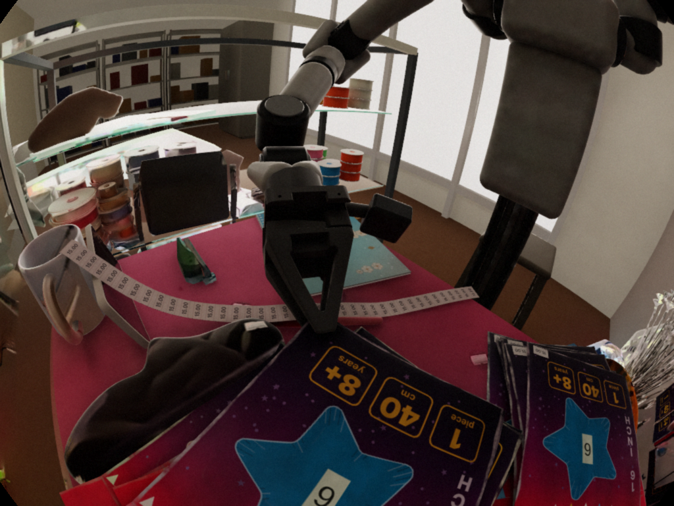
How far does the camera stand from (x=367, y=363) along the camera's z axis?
190 mm

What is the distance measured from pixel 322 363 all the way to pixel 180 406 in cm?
11.3

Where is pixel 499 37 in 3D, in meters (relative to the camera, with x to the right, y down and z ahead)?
(0.322, -0.427, 0.375)

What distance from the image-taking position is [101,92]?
0.448m

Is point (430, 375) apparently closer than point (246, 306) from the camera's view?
Yes

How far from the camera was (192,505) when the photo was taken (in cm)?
9.3

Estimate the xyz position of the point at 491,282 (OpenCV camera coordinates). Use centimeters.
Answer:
(38.7, 7.5, 62.9)

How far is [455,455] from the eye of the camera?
0.139 meters

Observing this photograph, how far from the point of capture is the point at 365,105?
98.4cm

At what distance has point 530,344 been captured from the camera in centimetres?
24.2

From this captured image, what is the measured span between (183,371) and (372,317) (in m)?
0.184

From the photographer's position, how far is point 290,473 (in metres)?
0.122

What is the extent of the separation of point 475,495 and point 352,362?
5.16 inches

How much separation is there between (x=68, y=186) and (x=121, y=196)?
216 mm

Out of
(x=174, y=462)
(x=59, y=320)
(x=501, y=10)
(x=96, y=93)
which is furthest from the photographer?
(x=96, y=93)

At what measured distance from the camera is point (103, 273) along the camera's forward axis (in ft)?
0.630

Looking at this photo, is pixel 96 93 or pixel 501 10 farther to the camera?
pixel 96 93
